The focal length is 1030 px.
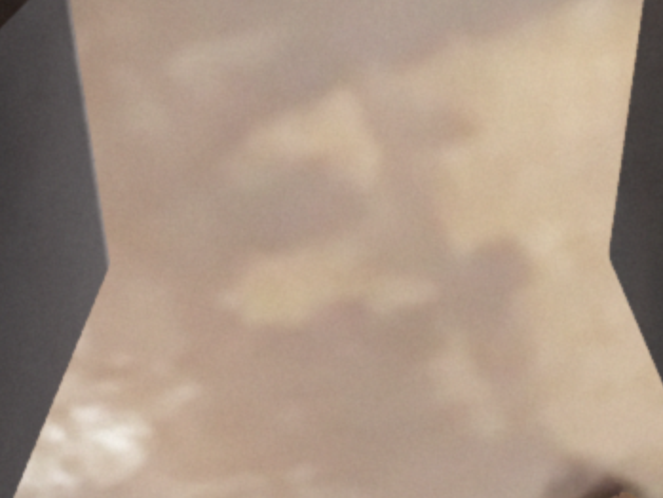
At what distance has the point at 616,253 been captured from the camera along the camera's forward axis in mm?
95

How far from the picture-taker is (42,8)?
0.08m

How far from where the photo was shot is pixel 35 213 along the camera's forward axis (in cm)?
7.6

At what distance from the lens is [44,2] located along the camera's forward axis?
0.261 feet

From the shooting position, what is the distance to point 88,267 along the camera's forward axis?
9.1cm

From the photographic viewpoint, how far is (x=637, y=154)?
0.09m
